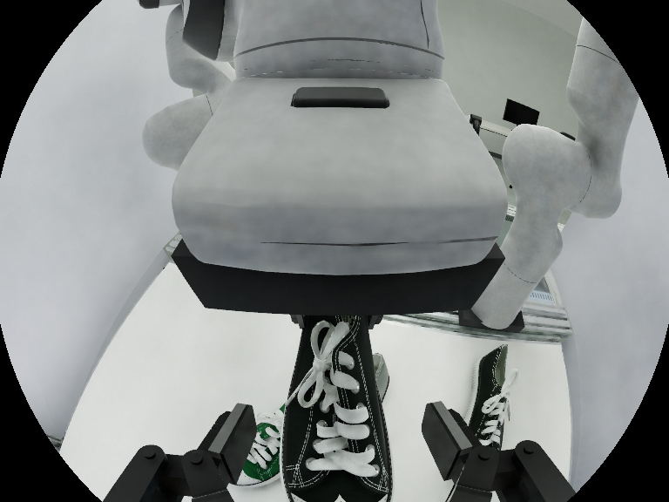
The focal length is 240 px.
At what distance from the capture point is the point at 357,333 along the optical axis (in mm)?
170

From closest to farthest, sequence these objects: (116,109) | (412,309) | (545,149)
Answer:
(412,309), (545,149), (116,109)

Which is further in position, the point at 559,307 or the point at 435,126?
the point at 559,307

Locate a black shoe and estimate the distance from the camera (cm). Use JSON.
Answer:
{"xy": [489, 430], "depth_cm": 23.3}

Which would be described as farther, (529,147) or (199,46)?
(529,147)

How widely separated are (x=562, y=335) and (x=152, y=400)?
39.26 inches

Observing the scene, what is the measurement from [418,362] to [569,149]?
434 millimetres

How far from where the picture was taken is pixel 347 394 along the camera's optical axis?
0.430ft

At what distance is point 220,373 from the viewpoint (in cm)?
37.2

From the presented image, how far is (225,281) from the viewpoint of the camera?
59mm

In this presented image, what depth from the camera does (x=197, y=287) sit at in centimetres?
6.2

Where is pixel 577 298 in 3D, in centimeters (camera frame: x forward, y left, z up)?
(39.3, -67.6, -13.2)

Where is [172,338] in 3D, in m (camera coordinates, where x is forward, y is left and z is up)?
(0.412, 0.358, -0.194)

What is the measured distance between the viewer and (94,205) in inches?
13.69

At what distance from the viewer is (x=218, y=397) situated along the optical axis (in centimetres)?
33.6

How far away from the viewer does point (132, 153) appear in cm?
42.4

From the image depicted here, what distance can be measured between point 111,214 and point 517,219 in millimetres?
880

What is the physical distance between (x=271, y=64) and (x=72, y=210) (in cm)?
62.1
